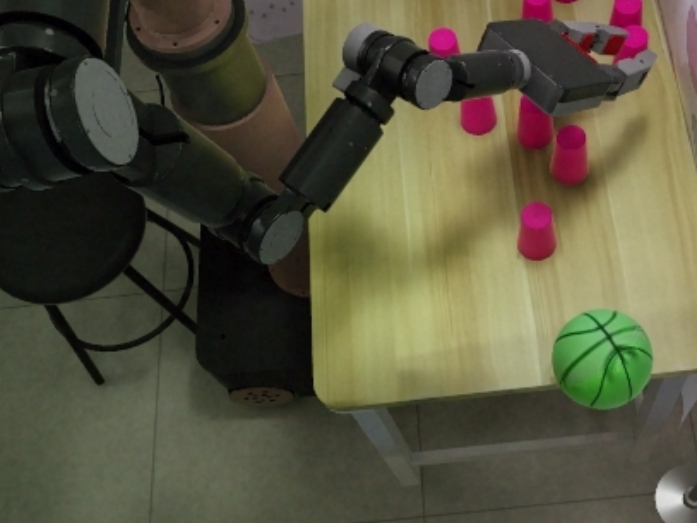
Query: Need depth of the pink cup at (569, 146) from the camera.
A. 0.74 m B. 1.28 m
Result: B
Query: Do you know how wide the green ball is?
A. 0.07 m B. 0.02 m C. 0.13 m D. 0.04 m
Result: C
